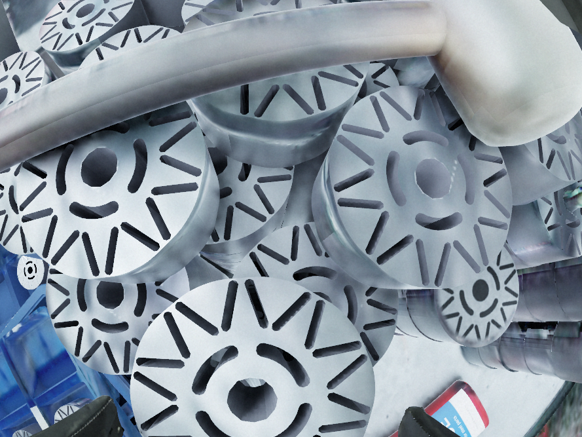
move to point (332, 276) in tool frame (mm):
32 right, 18 up, 70 forward
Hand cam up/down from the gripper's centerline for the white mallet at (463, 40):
up
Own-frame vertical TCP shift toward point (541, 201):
up
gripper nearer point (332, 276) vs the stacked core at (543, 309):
point (332, 276)
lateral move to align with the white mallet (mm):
60 right
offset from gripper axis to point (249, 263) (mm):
5 left, 29 up
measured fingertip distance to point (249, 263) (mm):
68
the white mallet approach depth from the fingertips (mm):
22
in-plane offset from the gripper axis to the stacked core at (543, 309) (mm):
231 right, 42 down
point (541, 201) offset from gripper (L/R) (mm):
169 right
